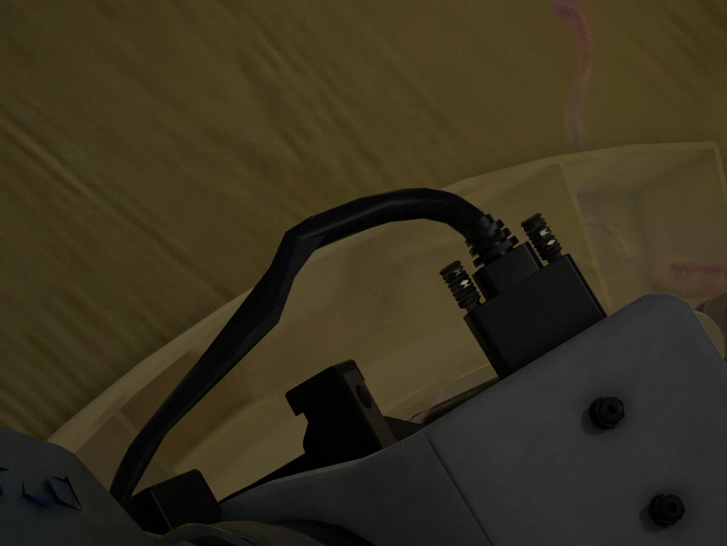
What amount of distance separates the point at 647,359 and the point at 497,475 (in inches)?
1.36

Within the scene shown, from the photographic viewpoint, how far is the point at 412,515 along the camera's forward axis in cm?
44.8

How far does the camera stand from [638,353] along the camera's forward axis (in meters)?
0.45

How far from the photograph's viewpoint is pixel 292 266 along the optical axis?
0.45m

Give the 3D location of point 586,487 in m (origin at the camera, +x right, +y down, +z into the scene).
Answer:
(0.040, 0.038, 0.443)

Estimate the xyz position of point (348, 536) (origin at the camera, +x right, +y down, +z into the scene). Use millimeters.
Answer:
(-3, 48, 454)

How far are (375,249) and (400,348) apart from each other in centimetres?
2.9

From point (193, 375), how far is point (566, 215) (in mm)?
281

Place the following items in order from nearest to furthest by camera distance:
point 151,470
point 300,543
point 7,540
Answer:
1. point 7,540
2. point 300,543
3. point 151,470

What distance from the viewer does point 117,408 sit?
2.008ft

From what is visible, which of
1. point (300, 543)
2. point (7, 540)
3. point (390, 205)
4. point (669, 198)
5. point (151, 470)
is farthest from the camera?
point (669, 198)

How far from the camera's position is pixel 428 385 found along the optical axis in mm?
663

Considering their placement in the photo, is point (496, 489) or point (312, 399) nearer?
point (496, 489)

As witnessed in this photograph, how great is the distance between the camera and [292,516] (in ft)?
1.50

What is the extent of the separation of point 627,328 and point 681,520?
35 millimetres

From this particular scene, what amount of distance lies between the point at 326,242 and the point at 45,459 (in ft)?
0.35

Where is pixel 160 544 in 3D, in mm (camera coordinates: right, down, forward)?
(-31, 42, 388)

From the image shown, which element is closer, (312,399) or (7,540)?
(7,540)

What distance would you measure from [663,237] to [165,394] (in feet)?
0.58

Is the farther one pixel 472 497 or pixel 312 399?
pixel 312 399

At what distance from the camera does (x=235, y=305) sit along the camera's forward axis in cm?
63.8

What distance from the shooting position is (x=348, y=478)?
1.486ft

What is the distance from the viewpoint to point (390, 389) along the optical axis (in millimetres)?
703
